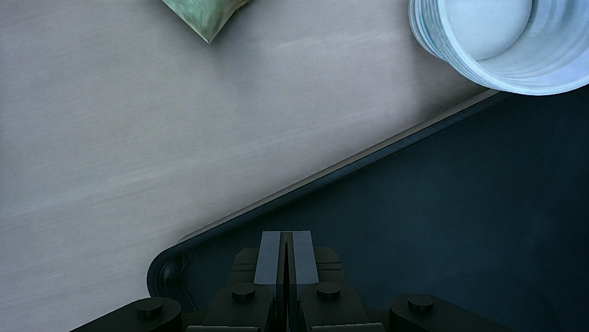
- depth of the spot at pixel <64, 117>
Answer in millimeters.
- Maybe 289mm.
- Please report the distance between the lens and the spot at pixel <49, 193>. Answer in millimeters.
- Approximately 298mm.
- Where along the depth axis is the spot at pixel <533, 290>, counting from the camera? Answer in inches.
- 11.9in or so.
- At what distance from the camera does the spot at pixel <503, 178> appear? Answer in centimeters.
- Roughly 29.0cm.
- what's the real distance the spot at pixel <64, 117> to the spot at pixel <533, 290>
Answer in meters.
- approx 0.274m
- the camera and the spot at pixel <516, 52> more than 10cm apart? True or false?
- true
